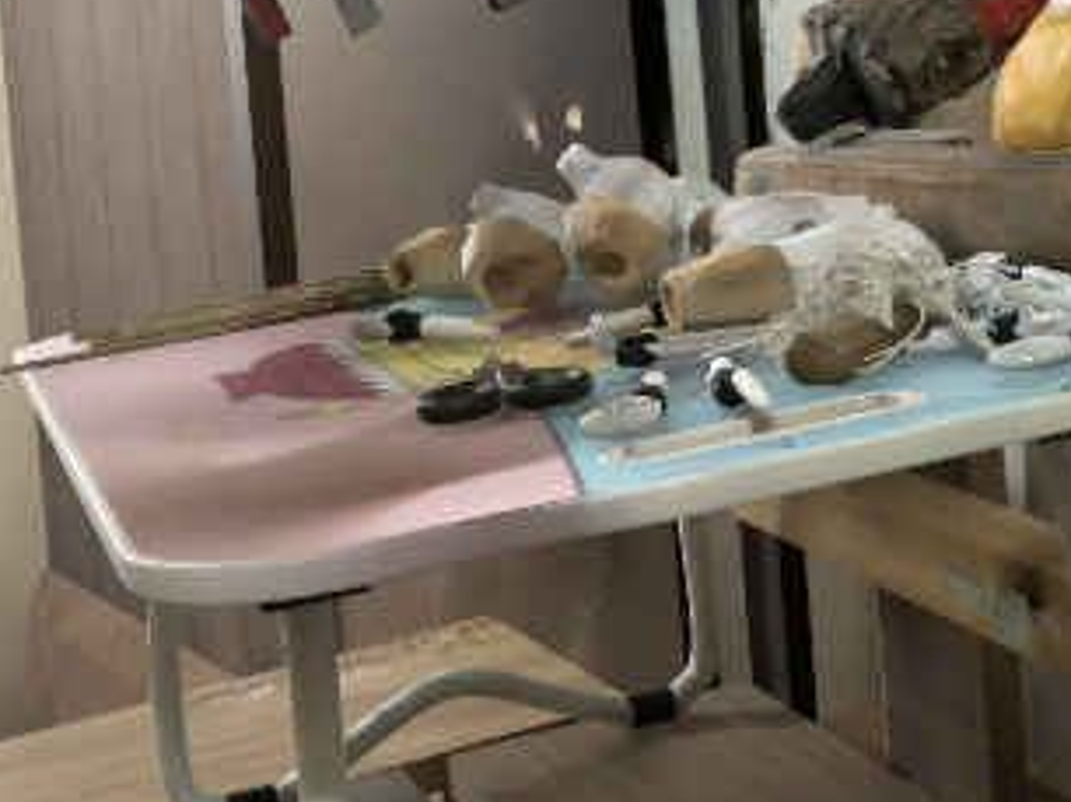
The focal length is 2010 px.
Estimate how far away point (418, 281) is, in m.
0.988
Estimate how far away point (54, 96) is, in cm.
242.7
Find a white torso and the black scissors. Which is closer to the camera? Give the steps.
White torso: pixel (607, 218), depth ≈ 94.6 cm
Black scissors: pixel (484, 401), depth ≈ 69.1 cm
Depths: 69.1 < 94.6
Closer: black scissors
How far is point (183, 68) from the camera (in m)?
2.026
